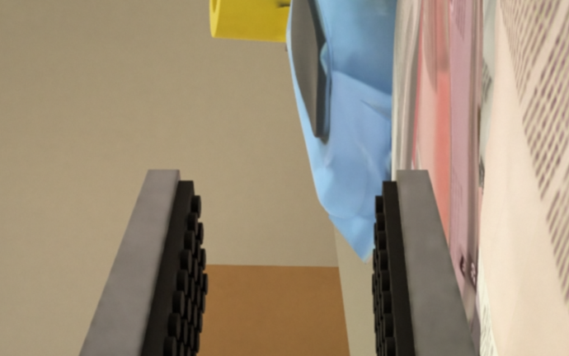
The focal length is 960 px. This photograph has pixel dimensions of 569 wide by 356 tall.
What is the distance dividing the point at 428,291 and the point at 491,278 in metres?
0.141

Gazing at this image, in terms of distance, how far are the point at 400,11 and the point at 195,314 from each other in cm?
25.5

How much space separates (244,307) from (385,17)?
1156 mm

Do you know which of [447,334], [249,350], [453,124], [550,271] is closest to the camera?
[447,334]

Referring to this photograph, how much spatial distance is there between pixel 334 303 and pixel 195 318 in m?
1.548

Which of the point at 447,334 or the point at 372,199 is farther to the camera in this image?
the point at 372,199

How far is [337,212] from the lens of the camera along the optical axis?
55.6 cm

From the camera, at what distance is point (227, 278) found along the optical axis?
5.449ft

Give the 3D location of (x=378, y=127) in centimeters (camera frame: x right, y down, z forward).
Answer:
(4.9, -2.6, 49.8)

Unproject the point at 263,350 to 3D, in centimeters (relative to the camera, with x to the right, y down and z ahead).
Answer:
(-3.4, 28.4, 158.3)

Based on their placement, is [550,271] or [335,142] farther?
[335,142]

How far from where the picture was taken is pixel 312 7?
0.546 meters

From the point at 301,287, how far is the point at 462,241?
1.354 metres

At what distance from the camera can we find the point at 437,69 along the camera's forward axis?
27.6 cm

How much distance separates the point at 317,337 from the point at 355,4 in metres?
1.146

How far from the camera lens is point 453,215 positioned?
337 mm

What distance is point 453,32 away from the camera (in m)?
0.299

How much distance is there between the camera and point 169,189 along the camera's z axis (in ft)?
0.429

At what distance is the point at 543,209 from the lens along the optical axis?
203 mm

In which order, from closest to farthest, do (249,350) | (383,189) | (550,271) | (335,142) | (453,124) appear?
(383,189) → (550,271) → (453,124) → (335,142) → (249,350)

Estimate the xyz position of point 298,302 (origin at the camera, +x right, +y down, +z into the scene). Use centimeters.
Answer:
(2.5, 21.4, 165.3)

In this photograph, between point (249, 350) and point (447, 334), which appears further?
point (249, 350)

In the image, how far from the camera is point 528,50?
21.6cm
